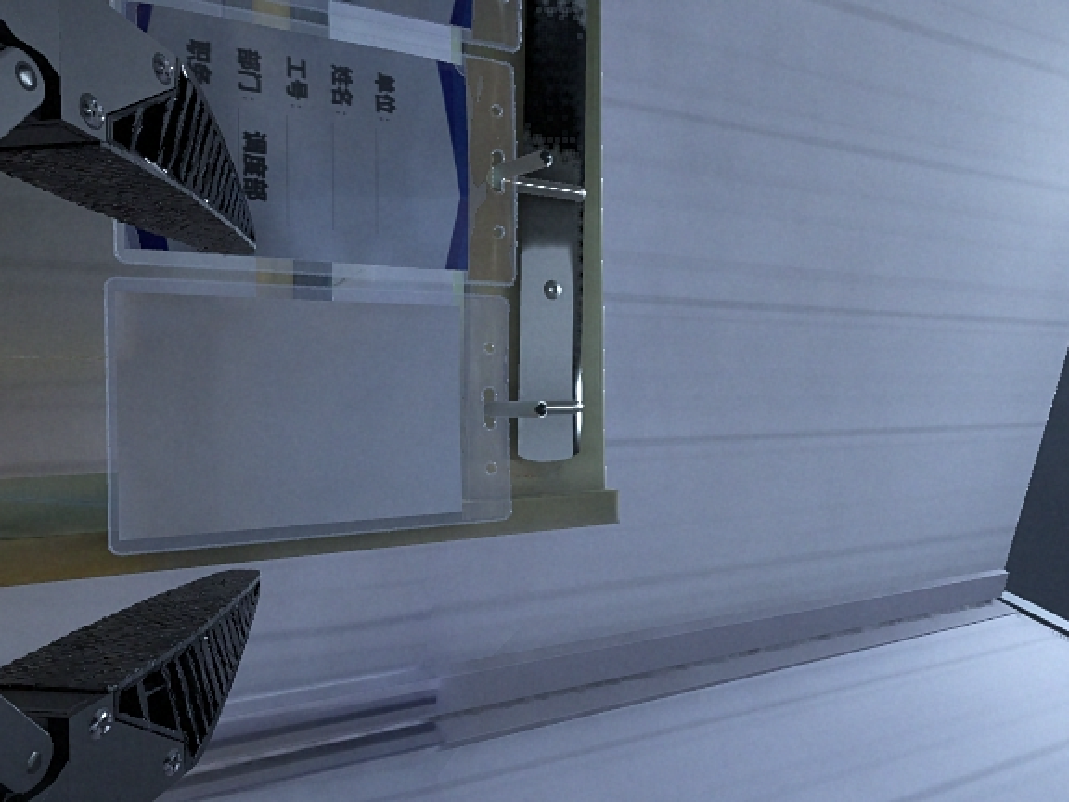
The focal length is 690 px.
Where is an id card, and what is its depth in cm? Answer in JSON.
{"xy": [401, 381], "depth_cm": 21.7}
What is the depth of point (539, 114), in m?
0.25
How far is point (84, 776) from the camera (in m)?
0.11
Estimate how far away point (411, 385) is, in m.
0.22
